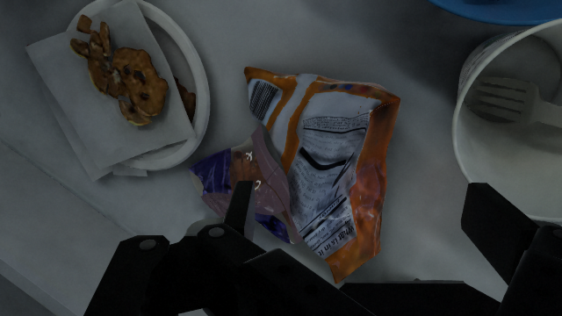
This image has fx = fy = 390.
What's nearer the fingertips, the snack bag near [327, 175] or the brown snack near [134, 93]?
(A) the brown snack (B) the snack bag
B
What's nearer the fingertips, the plastic utensil near [549, 113] or the napkin near [104, 133]?
(A) the napkin (B) the plastic utensil
B
What's nearer the fingertips, the point at [306, 154] or the point at [90, 240]?
(A) the point at [90, 240] (B) the point at [306, 154]
B
What direction, left or right, puts the gripper in line with the point at [543, 18]?
(A) right (B) left
A
how far in front of the tool tip is the point at [543, 18], along the approach
(A) 8.5 centimeters (B) 2.6 centimeters (C) 4.7 centimeters
C
